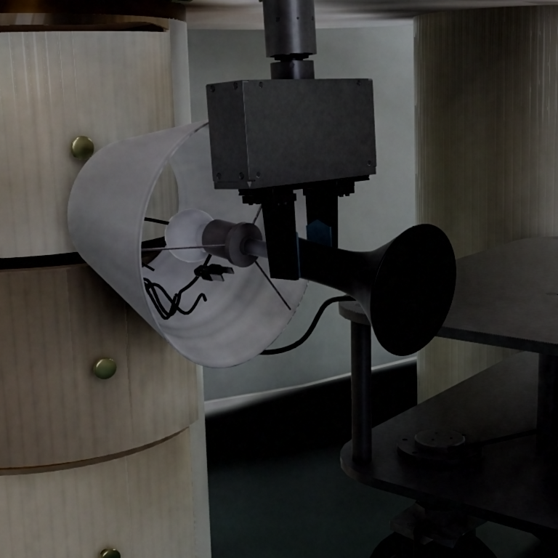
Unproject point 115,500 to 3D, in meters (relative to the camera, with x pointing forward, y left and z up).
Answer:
(1.044, 0.180, -0.245)

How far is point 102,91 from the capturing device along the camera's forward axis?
3.170 ft

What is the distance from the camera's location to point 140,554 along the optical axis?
107.4 centimetres

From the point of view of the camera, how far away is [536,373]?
1.222 meters

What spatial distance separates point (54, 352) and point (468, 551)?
0.465m

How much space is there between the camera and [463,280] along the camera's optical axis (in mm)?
1021

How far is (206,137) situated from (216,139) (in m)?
0.180

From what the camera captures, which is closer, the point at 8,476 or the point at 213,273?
the point at 213,273

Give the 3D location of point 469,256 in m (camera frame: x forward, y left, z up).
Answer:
(1.162, -0.235, 0.027)

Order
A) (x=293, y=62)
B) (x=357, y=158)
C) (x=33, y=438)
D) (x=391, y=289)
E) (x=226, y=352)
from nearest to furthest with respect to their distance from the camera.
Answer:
(x=391, y=289)
(x=293, y=62)
(x=357, y=158)
(x=226, y=352)
(x=33, y=438)

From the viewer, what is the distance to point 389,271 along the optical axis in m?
0.691

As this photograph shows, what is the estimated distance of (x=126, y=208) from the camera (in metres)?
0.798

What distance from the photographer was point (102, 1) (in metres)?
0.954

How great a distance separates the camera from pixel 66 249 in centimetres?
97.4

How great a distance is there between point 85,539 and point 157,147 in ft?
1.536

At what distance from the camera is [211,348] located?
89.9 cm

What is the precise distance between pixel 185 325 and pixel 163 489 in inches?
10.28

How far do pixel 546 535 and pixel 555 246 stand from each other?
0.508 meters

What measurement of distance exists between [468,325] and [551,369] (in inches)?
6.62

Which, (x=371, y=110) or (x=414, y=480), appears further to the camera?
(x=414, y=480)

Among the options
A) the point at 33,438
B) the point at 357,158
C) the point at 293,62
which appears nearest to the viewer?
the point at 293,62

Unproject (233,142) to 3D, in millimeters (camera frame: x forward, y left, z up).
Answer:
(729, 35, 105)

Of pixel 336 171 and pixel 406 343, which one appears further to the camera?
pixel 336 171
